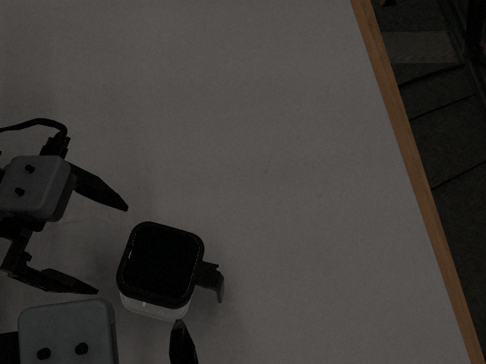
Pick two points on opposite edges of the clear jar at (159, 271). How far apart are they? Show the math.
Physical span ≈ 10.7 cm
Edges: (120, 260), (224, 290)
Span in pixels = √((224 − 120)² + (290 − 260)²) = 108 px
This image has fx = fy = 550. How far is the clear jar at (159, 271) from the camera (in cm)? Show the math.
Distance = focal length × physical span ÷ span in pixels = 550 × 10.7 ÷ 108 = 54.5 cm
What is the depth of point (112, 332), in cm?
30.8
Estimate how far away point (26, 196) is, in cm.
41.3
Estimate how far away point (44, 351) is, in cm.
28.5
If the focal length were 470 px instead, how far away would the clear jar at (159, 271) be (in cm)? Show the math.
Distance = focal length × physical span ÷ span in pixels = 470 × 10.7 ÷ 108 = 46.6 cm
